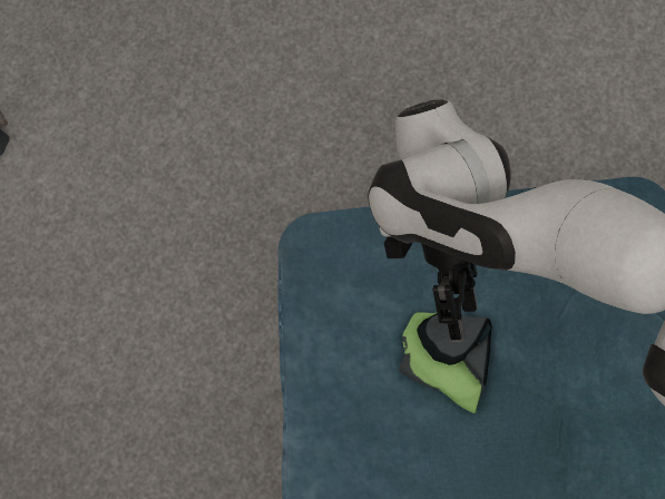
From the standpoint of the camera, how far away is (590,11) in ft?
7.86

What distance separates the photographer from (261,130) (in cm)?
243.5

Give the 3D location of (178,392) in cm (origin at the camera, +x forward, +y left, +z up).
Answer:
(226.4, 38.6, -36.1)

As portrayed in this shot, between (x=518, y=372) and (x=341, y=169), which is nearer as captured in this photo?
(x=518, y=372)

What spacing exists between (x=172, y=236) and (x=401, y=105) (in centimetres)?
70.4

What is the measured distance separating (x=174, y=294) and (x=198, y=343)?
14.8 centimetres

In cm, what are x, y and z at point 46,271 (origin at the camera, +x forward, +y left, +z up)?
(240.8, 75.6, -5.8)

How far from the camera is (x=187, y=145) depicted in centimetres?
245.3

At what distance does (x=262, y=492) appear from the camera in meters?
2.16

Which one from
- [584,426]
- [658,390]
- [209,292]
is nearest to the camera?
[658,390]

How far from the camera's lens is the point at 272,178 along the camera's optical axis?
94.13 inches

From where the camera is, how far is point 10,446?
2.29 metres

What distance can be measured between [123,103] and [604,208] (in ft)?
6.26

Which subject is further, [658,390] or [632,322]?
[632,322]

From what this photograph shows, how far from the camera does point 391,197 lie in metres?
1.05

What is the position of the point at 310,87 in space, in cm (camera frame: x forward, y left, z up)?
(245.0, 5.9, 44.1)

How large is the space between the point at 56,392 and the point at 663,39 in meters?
1.83

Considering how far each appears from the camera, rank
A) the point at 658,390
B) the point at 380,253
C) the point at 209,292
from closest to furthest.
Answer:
the point at 658,390, the point at 380,253, the point at 209,292

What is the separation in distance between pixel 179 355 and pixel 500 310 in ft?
3.54

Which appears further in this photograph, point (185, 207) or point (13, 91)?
point (13, 91)

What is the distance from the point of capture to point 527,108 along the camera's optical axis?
2.34m

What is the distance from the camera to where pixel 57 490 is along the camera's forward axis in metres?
2.24

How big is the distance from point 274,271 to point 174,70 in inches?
25.87
